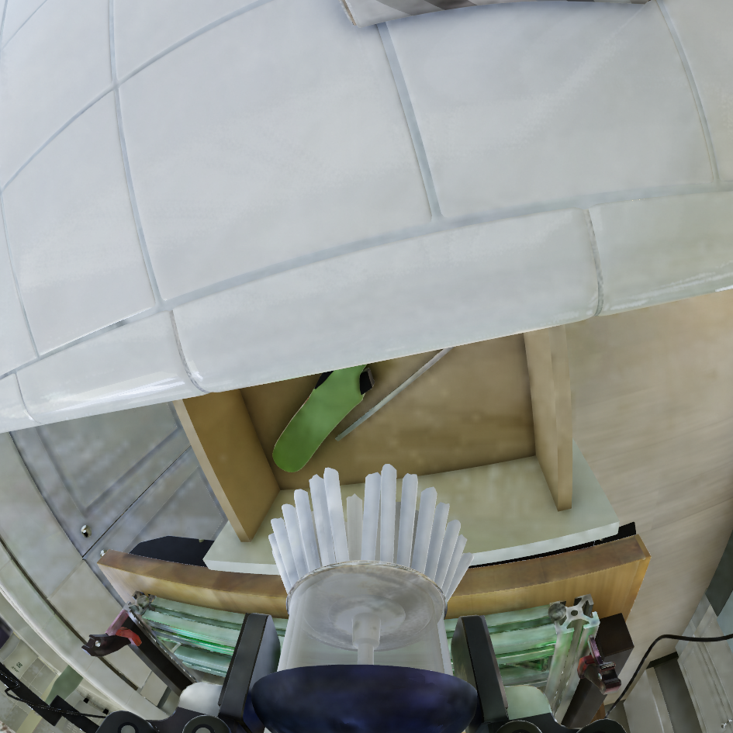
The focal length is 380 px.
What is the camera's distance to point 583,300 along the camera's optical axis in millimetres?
111

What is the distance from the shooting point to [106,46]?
10.2 cm

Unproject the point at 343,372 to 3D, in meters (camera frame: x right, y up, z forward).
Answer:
(-0.018, -0.005, 0.302)

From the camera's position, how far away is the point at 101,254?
0.14 meters

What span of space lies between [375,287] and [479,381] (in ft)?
0.69

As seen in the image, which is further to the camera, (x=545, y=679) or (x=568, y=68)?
(x=545, y=679)

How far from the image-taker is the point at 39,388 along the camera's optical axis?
170 millimetres

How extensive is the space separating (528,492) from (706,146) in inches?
10.51

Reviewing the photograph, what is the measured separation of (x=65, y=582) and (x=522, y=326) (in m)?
1.00

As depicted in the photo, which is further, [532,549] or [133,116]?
[532,549]

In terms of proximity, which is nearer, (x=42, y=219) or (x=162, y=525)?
(x=42, y=219)

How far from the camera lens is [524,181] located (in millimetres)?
104

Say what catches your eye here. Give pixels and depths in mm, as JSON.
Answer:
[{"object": "thin rod", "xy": [427, 365], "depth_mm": 305}, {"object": "dish brush", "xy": [367, 587], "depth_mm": 91}, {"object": "green-handled utensil", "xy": [315, 425], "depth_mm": 322}]

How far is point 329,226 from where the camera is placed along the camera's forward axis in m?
0.12

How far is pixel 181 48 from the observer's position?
10.1 cm

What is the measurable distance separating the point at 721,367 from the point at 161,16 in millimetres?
1570

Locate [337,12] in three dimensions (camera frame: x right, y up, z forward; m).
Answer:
(-0.011, 0.121, 0.091)

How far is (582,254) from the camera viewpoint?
0.11 metres
